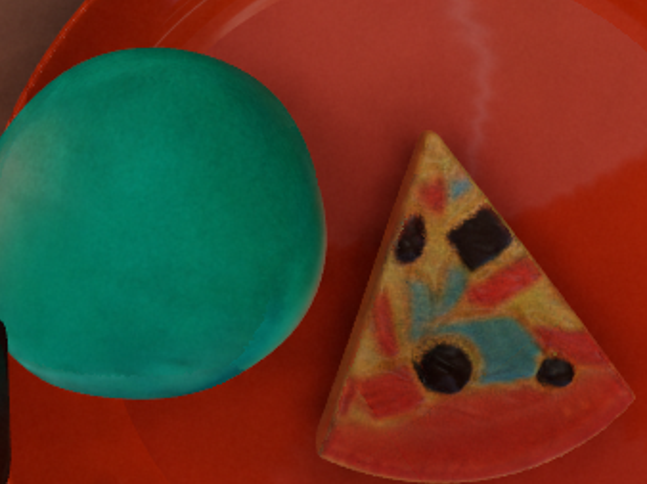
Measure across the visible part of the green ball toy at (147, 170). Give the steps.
True span ≈ 5.9 cm
Edges: (147, 47), (147, 399)
Span in pixels = 399 - 47 = 352 px
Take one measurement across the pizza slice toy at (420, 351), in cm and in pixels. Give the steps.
True span ≈ 5.6 cm
Edges: (318, 430), (537, 262)
Span in pixels = sqrt((537 - 318)^2 + (430 - 262)^2) = 276 px
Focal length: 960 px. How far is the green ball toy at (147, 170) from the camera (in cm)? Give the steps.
Depth = focal length * true span / span in pixels = 960 * 5.9 / 352 = 16.1 cm
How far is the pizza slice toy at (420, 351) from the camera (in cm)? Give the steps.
Depth = focal length * true span / span in pixels = 960 * 5.6 / 276 = 19.5 cm
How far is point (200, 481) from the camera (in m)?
0.211
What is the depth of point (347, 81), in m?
0.207
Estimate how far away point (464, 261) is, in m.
0.190
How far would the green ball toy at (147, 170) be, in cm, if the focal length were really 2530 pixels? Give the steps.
Depth = focal length * true span / span in pixels = 2530 * 5.9 / 352 = 42.4 cm
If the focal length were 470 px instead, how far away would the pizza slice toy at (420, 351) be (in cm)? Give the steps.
Depth = focal length * true span / span in pixels = 470 * 5.6 / 276 = 9.5 cm
